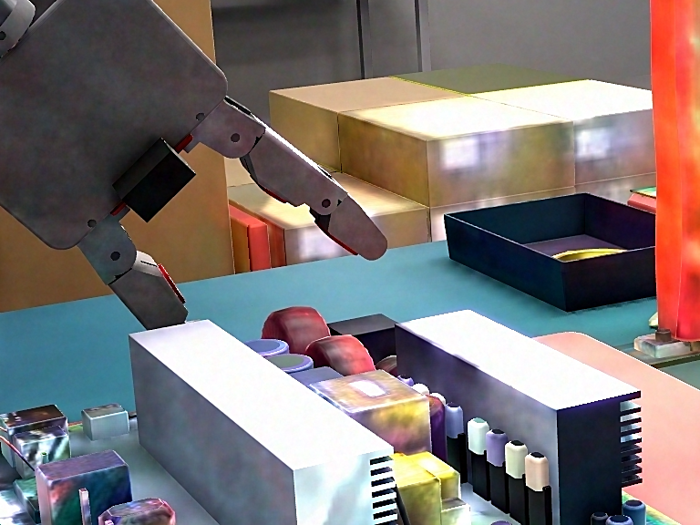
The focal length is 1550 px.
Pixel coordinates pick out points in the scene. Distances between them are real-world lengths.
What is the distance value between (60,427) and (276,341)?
13.4 centimetres

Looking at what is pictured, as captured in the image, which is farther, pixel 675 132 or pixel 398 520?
pixel 675 132

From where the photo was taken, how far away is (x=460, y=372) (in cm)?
81.6

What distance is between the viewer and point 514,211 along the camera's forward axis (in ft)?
4.48

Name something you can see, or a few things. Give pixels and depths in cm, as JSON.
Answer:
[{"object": "black tray", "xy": [539, 227], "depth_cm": 137.8}]

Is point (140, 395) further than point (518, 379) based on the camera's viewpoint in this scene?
Yes

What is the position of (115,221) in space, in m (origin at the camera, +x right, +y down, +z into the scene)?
(-0.139, -0.025, 0.921)

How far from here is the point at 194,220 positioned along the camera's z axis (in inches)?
113.13

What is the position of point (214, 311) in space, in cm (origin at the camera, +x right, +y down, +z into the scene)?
(-10.8, 3.9, 123.9)

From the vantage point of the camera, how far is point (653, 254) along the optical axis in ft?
3.88

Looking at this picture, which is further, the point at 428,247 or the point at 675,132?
the point at 428,247

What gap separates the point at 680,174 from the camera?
3.372 ft

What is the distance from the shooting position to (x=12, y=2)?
0.85 metres

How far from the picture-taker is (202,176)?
2.86m

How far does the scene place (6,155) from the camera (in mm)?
878

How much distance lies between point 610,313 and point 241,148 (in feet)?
1.18

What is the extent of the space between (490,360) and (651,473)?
0.11 meters

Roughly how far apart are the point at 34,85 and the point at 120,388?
0.884ft
